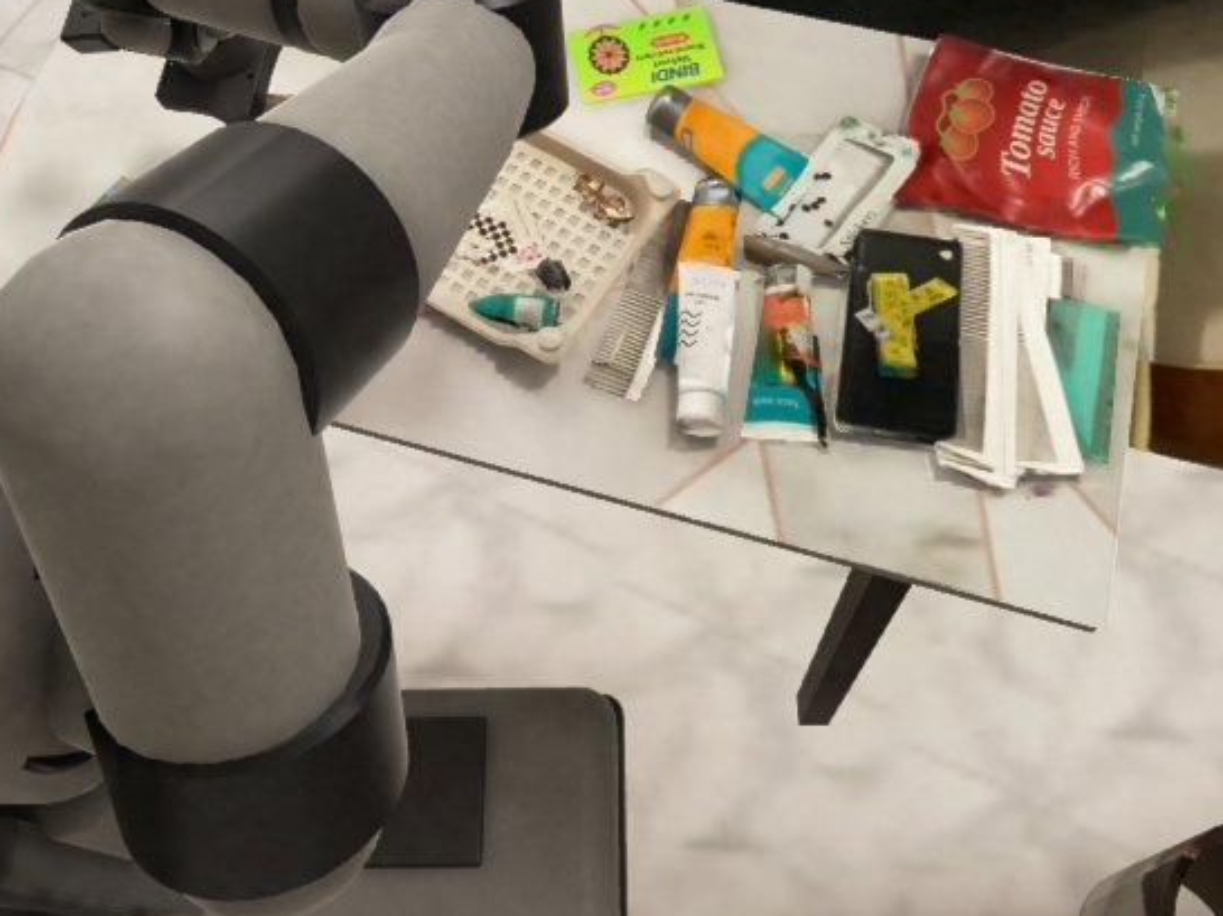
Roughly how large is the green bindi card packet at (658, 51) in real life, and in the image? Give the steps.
True size ≈ 11.8 cm
Opposite edges: (576, 68), (711, 41)
Size in the image = sqrt((711 - 576)^2 + (68 - 41)^2) = 138 px
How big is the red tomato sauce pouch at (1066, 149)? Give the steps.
True size ≈ 20.1 cm
Opposite edges: (909, 112), (1166, 173)
Size in the image = sqrt((1166 - 909)^2 + (173 - 112)^2) = 264 px
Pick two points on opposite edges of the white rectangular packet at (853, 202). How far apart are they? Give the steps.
True size ≈ 7.7 cm
Opposite edges: (806, 166), (881, 223)
Size in the image = sqrt((881 - 806)^2 + (223 - 166)^2) = 94 px
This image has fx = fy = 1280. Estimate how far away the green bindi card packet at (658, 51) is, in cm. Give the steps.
Distance from the camera = focal length * true size / size in the image = 1280 * 11.8 / 138 = 109.4 cm
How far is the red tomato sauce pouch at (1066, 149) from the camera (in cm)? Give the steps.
Distance from the camera = focal length * true size / size in the image = 1280 * 20.1 / 264 = 97.5 cm
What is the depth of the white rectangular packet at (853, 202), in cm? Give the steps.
Distance from the camera = focal length * true size / size in the image = 1280 * 7.7 / 94 = 104.9 cm
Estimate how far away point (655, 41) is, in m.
1.091
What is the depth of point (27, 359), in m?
0.299
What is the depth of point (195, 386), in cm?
30.4
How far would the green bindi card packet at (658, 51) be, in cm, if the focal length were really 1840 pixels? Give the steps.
Distance from the camera = focal length * true size / size in the image = 1840 * 11.8 / 138 = 157.3 cm
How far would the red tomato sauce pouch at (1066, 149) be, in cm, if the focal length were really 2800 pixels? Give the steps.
Distance from the camera = focal length * true size / size in the image = 2800 * 20.1 / 264 = 213.2 cm
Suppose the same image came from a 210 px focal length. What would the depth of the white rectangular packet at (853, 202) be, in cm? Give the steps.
Distance from the camera = focal length * true size / size in the image = 210 * 7.7 / 94 = 17.2 cm
